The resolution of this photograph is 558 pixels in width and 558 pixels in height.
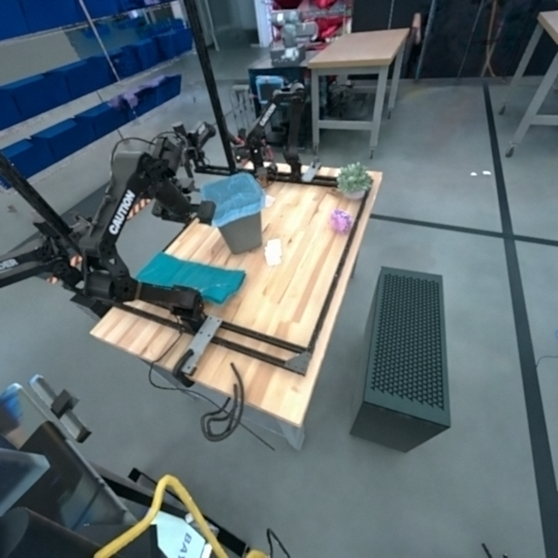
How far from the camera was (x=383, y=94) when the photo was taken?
8.001 ft

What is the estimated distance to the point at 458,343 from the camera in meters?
1.483

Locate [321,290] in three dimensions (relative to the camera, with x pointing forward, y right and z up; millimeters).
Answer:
(894, 145, -38)

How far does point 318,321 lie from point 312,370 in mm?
147

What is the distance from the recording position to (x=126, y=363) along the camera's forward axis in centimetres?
164.8

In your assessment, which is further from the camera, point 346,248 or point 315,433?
point 315,433

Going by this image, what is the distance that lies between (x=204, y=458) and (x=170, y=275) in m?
0.921

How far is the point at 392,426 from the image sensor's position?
92.9cm

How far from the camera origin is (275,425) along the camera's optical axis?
1.109 m

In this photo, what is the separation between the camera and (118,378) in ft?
5.220

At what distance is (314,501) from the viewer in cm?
112.0

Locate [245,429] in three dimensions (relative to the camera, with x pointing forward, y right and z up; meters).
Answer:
(1.329, -0.171, -0.762)

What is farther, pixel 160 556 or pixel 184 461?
pixel 184 461

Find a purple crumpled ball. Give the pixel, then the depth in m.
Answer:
(342, 219), 1.020 m

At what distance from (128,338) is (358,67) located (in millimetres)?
2858

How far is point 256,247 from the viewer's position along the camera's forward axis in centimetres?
106.1

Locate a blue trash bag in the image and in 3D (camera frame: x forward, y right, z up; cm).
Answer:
[235,200], at (86.7, -14.2, 25.7)

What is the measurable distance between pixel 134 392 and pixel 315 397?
1.037m

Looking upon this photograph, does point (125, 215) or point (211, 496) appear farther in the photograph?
point (211, 496)

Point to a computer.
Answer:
(390, 406)

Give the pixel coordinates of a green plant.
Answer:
[351, 183]
